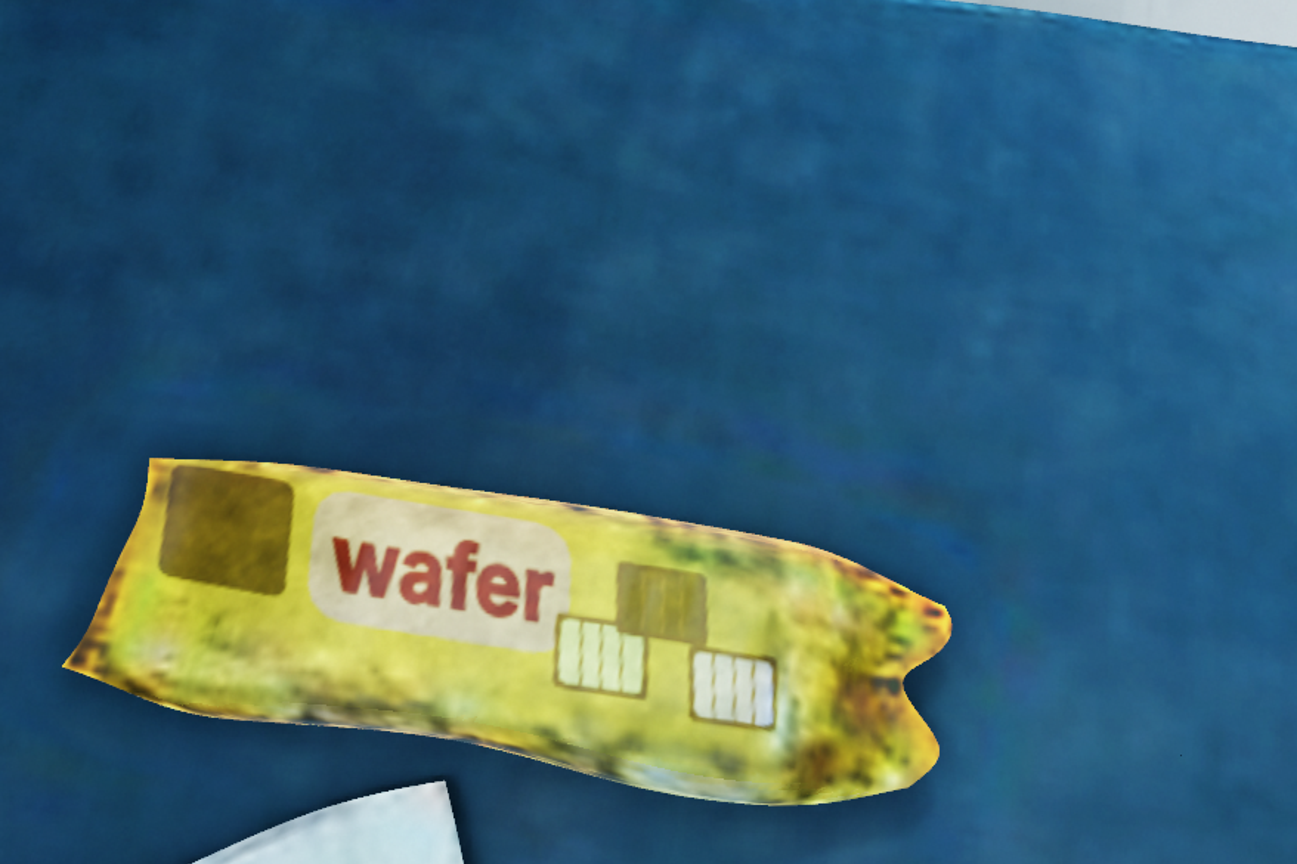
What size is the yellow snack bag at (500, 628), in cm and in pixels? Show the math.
True size ≈ 20.1 cm
Endpoints: (116, 564), (906, 696)
Size in the image = √((906 − 116)² + (696 − 564)²) = 801 px
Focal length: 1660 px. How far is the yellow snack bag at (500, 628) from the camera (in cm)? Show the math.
Depth = focal length × true size / size in the image = 1660 × 20.1 / 801 = 41.7 cm
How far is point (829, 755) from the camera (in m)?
0.389
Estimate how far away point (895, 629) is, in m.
0.410
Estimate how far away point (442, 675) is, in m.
0.386
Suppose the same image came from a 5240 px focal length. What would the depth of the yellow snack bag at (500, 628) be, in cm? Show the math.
Depth = focal length × true size / size in the image = 5240 × 20.1 / 801 = 131.5 cm
